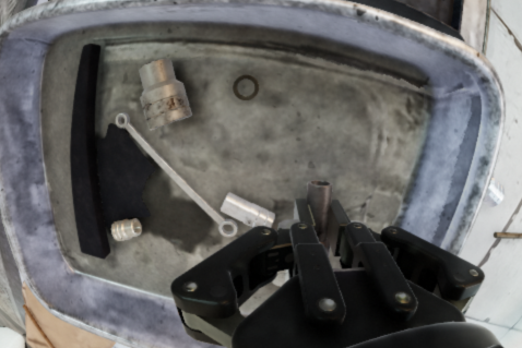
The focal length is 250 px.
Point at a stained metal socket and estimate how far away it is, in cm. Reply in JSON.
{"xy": [164, 99], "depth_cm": 13.7}
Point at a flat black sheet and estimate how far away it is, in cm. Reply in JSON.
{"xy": [126, 200], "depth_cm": 19.0}
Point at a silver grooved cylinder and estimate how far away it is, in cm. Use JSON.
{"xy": [232, 208], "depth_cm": 17.9}
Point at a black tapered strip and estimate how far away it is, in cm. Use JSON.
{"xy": [86, 74], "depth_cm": 13.9}
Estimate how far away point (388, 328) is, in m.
0.07
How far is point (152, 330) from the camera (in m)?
0.20
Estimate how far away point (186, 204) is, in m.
0.19
